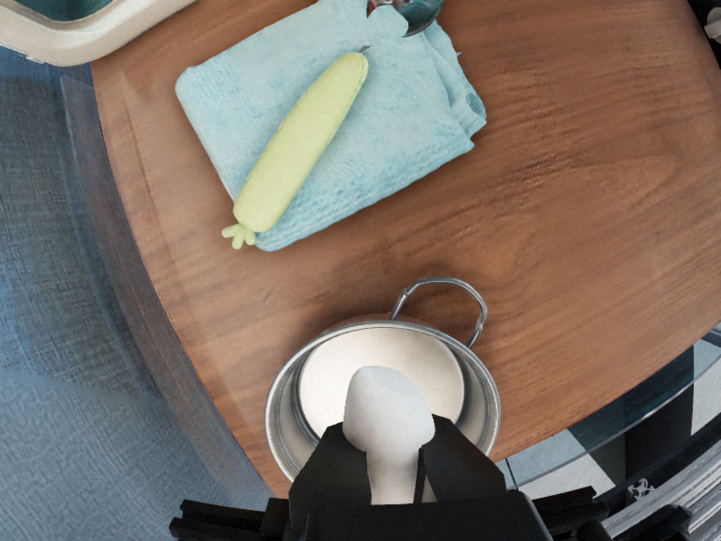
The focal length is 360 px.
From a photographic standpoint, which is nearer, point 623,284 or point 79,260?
point 623,284

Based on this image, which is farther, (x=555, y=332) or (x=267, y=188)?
(x=555, y=332)

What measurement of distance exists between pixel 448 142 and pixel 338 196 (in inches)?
2.00

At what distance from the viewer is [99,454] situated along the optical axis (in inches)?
5.99

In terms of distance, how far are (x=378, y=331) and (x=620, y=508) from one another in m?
0.308

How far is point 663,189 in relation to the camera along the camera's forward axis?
0.491 ft

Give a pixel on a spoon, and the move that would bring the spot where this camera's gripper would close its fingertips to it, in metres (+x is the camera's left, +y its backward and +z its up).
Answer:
(261, 201), offset (0.047, -0.031, 0.081)

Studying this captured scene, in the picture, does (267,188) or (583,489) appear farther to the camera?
(267,188)

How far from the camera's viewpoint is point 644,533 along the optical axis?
174mm

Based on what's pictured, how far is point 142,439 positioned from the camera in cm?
18.6

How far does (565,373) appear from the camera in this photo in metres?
0.166

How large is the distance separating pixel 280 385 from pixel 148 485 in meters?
0.137

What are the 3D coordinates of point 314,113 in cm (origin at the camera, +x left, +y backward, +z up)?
(1.8, -13.1, 6.1)

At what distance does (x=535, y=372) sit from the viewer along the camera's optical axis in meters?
0.166

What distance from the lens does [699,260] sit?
154 mm

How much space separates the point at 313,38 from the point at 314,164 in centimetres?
6.1

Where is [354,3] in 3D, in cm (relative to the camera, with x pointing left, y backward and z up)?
(0.3, -13.2, 12.0)

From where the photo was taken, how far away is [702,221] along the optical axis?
0.495 feet
